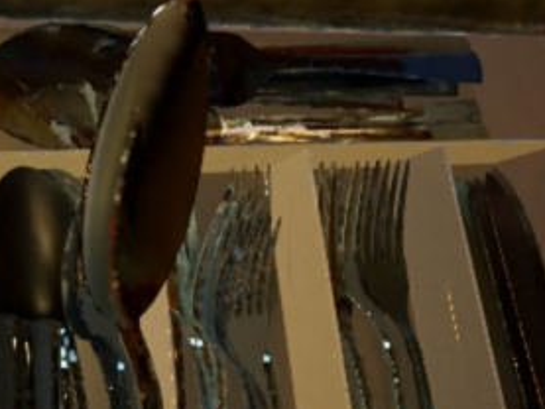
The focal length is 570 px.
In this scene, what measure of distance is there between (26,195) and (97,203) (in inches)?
4.68

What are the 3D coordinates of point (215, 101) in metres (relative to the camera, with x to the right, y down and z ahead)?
(-0.026, -0.046, 0.253)

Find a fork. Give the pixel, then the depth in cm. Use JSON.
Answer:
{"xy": [219, 402], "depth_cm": 25.3}

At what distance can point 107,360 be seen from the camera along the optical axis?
0.24 metres

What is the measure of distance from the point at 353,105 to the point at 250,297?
0.12 metres

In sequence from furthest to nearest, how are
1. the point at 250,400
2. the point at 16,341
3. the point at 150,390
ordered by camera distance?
the point at 250,400 > the point at 16,341 > the point at 150,390

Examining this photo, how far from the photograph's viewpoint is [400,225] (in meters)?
0.32

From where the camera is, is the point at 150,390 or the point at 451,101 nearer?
the point at 150,390

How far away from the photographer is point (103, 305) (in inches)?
4.74

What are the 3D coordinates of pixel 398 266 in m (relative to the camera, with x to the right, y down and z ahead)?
(0.059, 0.029, 0.318)

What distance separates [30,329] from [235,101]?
13.1 centimetres

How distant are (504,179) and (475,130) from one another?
0.098 ft

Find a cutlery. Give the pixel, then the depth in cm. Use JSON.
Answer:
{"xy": [158, 172], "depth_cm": 13.5}

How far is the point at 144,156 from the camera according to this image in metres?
0.13

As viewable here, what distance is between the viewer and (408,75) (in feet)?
1.05

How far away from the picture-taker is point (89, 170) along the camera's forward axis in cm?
10.6

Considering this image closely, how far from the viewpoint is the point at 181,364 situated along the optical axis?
0.850 feet

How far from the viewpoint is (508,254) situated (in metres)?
0.33

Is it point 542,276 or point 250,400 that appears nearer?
point 250,400
